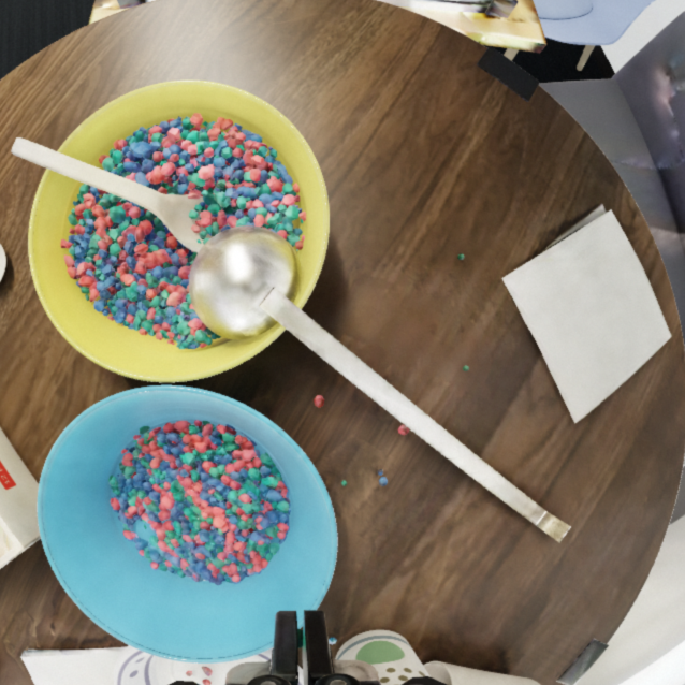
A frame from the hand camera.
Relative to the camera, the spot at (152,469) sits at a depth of 283 mm.
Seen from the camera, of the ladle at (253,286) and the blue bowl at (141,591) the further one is the blue bowl.
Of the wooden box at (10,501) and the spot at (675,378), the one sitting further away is the spot at (675,378).
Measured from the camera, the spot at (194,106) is 246 mm away.
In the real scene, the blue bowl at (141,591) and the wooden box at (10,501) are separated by 106 mm, point to point.
